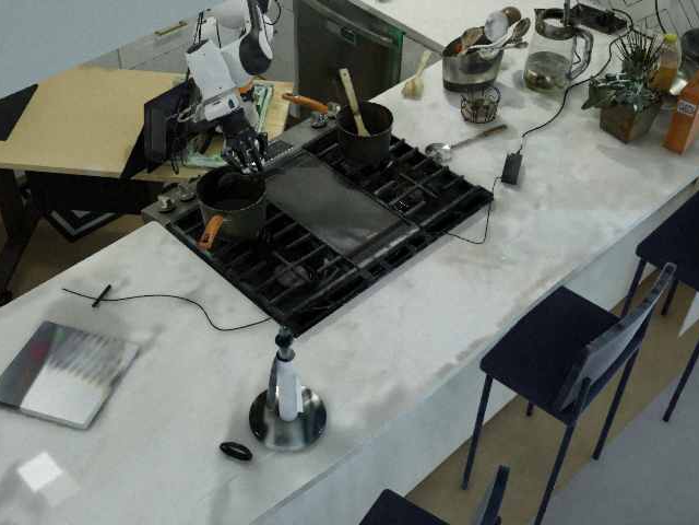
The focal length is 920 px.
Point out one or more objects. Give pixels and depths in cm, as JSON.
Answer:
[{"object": "glass kettle", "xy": [557, 46], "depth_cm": 294.3}, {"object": "bar stool", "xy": [554, 333], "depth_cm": 266.9}, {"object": "shut laptop", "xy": [33, 381], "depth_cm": 217.5}, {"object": "orange carton", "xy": [697, 93], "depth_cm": 271.6}]

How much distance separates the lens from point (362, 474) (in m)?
2.652

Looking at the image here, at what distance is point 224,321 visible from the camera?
234.2 cm

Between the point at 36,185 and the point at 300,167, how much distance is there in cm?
105.9

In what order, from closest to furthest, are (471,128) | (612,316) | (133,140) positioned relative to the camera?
(612,316) → (471,128) → (133,140)

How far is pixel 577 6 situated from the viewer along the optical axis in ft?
11.220

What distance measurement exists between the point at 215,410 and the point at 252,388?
104 millimetres

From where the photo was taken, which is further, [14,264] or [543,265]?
[14,264]

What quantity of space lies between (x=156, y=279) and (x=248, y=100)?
883mm

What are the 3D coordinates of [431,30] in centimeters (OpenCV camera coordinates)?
(29.8, -83.8, 332.8)

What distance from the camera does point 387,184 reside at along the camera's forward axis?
2679mm

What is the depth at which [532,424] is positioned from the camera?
10.628 feet

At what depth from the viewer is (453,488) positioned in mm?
3056

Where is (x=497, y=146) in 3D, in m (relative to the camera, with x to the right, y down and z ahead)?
(0.460, -0.362, 2.866)

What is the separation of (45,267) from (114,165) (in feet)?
2.872

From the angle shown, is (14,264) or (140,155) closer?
(140,155)

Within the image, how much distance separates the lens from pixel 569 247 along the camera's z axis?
2.557m

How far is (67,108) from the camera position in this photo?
128.71 inches
